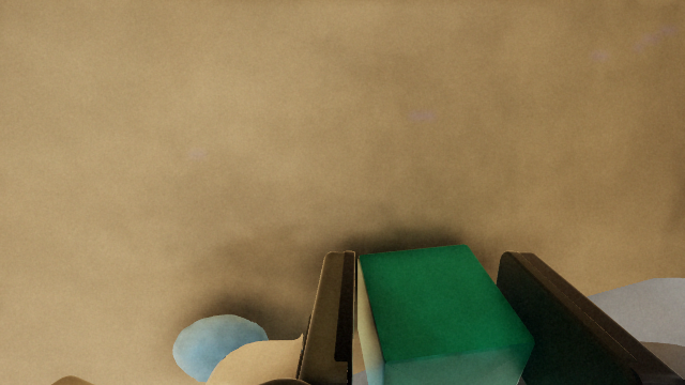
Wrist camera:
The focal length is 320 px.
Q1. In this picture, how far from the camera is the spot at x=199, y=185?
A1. 6.6 centimetres.

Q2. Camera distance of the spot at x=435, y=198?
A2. 7.7 centimetres.

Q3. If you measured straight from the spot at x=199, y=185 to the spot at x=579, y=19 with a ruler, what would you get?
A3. 8.0 centimetres.

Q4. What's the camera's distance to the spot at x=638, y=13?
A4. 6.1 centimetres.

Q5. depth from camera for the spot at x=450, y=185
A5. 7.6 centimetres.

